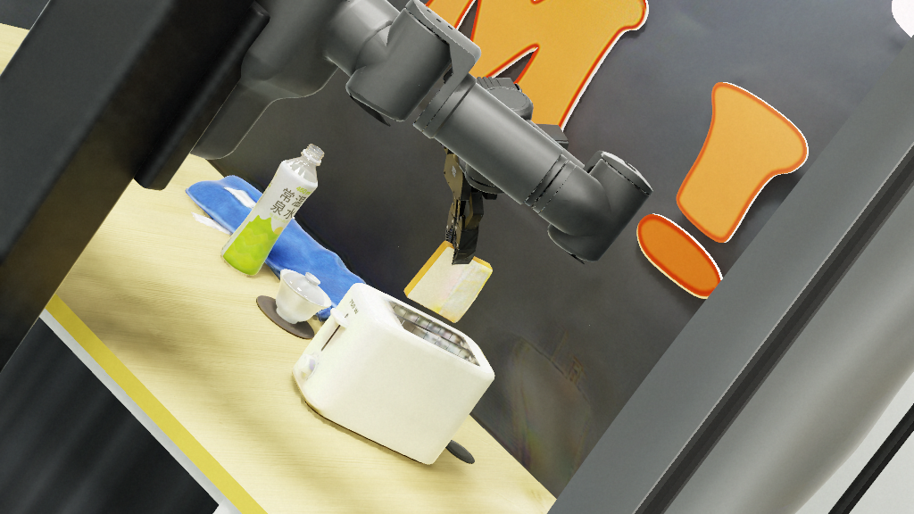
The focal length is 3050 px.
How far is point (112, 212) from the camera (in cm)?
436.7
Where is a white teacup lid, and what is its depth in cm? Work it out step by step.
Location: (309, 292)
Opposite edges: (289, 273), (323, 296)
Span in the image = √((323 − 289)² + (296 − 273)²) = 41 px
Actual span ≈ 6.0 cm
Depth = focal length × actual span / span in the image = 3050 × 6.0 / 41 = 446.3 cm
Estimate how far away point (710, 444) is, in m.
2.86
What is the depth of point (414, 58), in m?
3.69
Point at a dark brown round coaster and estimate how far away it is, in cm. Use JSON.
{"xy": [297, 331], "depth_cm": 440.9}
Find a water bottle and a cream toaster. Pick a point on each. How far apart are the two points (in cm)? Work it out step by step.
Water bottle: at (267, 211), depth ≈ 445.7 cm
Cream toaster: at (424, 395), depth ≈ 418.6 cm
Offset across the image ≈ 34.7 cm
Depth offset = 445.7 − 418.6 = 27.1 cm
Total distance = √(offset across the image² + depth offset²) = √(34.7² + 27.1²) = 44.0 cm
